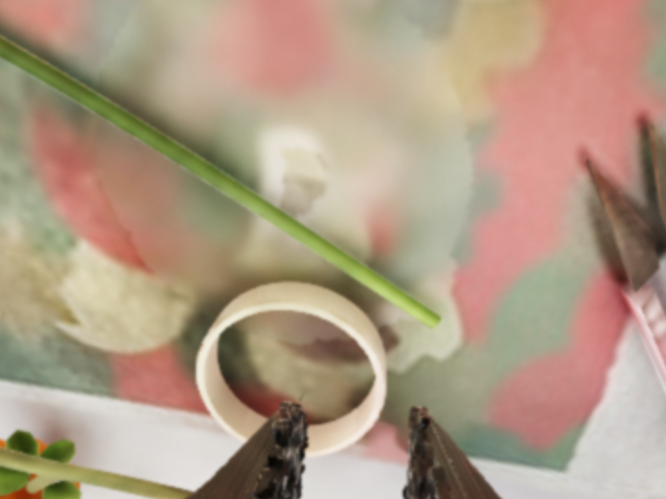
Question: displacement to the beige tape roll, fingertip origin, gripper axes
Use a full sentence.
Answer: The arm brings its fingertips to the beige tape roll by translating the gripper 0.0 cm to the right, 1.0 cm up and 2.3 cm forward.

